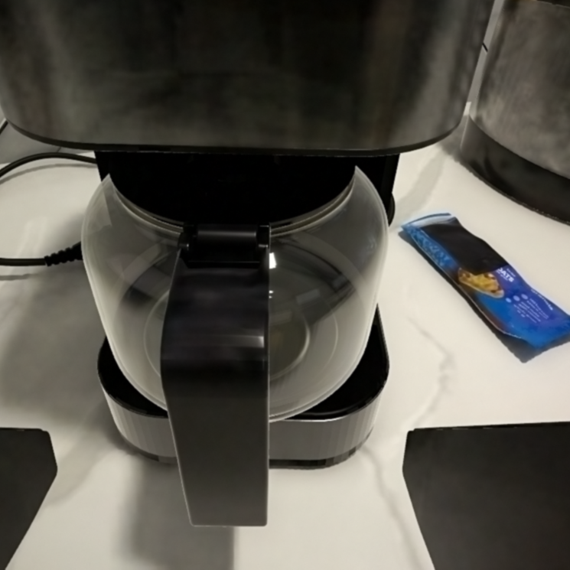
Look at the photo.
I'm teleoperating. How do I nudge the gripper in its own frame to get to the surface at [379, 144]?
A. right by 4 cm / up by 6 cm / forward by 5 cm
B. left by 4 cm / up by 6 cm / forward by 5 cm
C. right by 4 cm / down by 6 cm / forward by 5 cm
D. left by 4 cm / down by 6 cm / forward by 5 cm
A. right by 4 cm / up by 6 cm / forward by 5 cm
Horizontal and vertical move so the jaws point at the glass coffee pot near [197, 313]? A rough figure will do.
Left by 1 cm / up by 2 cm.
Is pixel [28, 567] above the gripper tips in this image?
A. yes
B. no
B. no
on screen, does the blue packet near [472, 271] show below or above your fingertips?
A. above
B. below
A. above
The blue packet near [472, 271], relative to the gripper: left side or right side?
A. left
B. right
B. right
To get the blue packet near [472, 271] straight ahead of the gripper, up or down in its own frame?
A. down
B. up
A. down
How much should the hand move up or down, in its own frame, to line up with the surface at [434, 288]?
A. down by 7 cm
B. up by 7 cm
A. down by 7 cm
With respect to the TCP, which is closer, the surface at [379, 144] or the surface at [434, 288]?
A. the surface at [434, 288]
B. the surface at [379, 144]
B. the surface at [379, 144]
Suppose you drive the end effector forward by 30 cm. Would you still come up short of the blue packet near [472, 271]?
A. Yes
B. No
B. No
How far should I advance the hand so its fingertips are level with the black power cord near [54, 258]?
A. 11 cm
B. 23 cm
B. 23 cm
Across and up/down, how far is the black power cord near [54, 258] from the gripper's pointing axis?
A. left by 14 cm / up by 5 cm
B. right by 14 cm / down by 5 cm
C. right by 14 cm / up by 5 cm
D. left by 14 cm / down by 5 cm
D. left by 14 cm / down by 5 cm
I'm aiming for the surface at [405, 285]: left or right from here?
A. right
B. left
A. right
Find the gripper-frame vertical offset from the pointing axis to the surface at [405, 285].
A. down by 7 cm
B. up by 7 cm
A. down by 7 cm
